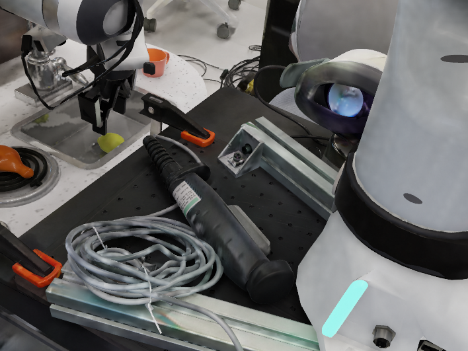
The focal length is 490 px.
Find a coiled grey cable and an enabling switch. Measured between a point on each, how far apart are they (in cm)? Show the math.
Coiled grey cable: pixel (138, 225), depth ≈ 48.4 cm
Enabling switch: pixel (233, 229), depth ≈ 48.6 cm
Difference in the image plane ≈ 9.4 cm
Depth difference = 48.6 - 48.4 = 0.2 cm
Total distance = √(difference in the image plane² + depth difference²) = √(9.4² + 0.2²) = 9.4 cm
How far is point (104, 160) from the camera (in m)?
0.82
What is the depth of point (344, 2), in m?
1.18
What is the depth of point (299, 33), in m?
1.21
